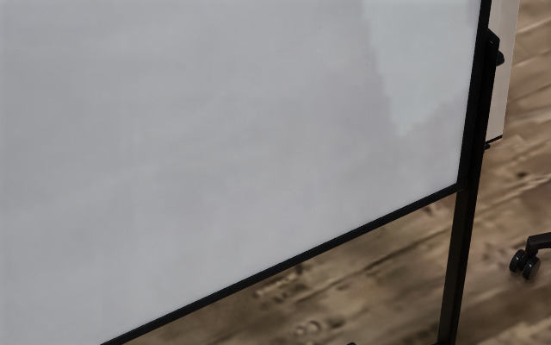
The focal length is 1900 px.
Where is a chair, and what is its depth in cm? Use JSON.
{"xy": [519, 259], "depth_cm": 413.9}
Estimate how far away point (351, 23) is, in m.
2.768
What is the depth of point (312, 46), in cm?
275.1
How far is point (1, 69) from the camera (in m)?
2.434
